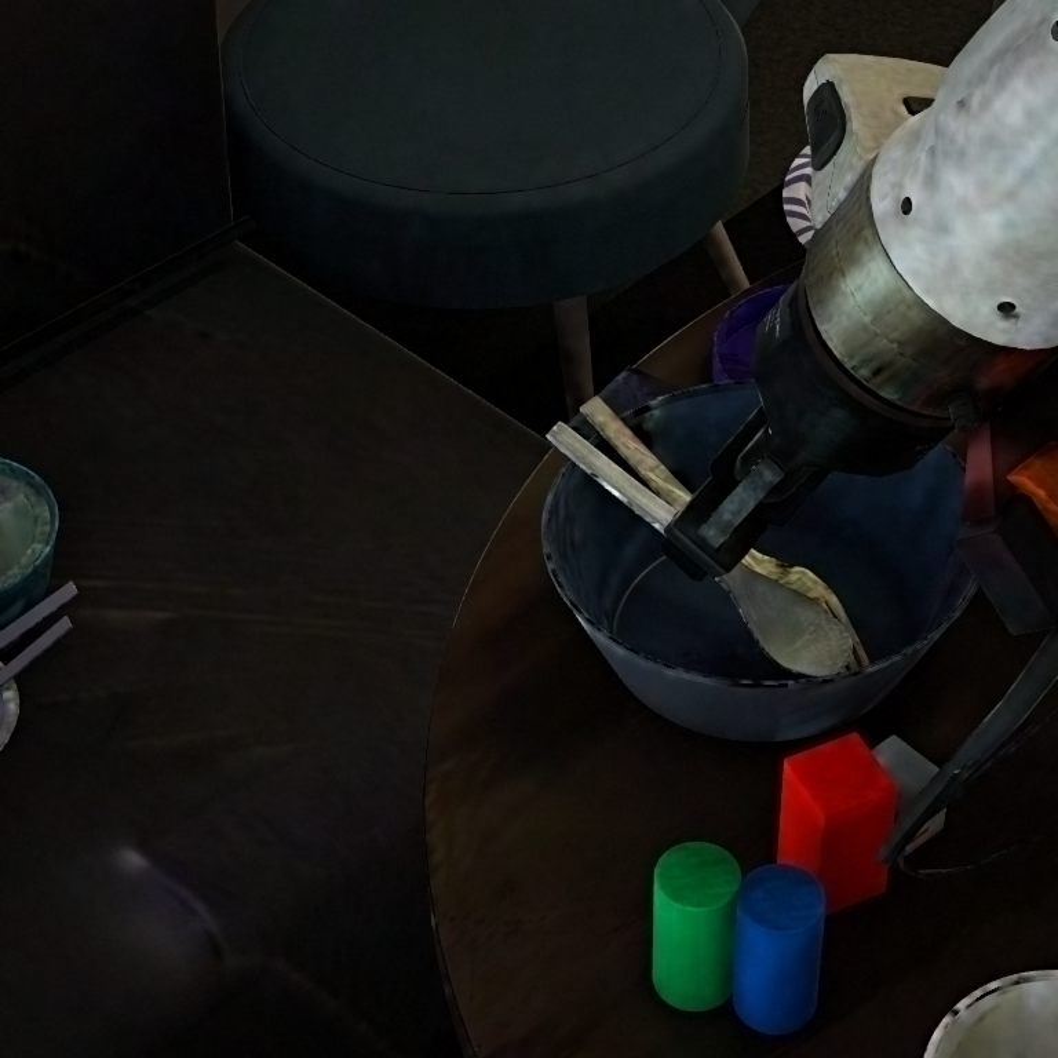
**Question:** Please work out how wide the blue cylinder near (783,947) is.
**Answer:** around 2.9cm

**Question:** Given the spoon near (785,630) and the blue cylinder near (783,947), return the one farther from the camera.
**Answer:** the spoon

